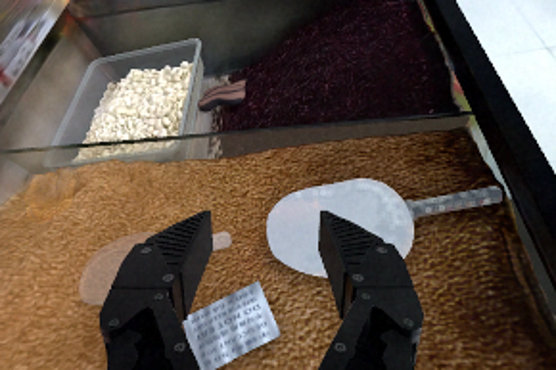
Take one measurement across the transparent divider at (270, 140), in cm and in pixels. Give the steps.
True span ≈ 73.2 cm
Endpoints: (13, 162), (467, 124)
Apparent span = √((467 - 13)² + (162 - 124)²) = 456 px
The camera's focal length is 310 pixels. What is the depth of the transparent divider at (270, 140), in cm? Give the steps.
Depth = focal length × true span / apparent span = 310 × 73.2 / 456 = 49.8 cm
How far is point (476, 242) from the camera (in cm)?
35.5
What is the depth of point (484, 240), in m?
0.352
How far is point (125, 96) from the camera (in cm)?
69.3
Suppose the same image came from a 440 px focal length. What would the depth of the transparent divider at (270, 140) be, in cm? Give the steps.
Depth = focal length × true span / apparent span = 440 × 73.2 / 456 = 70.6 cm
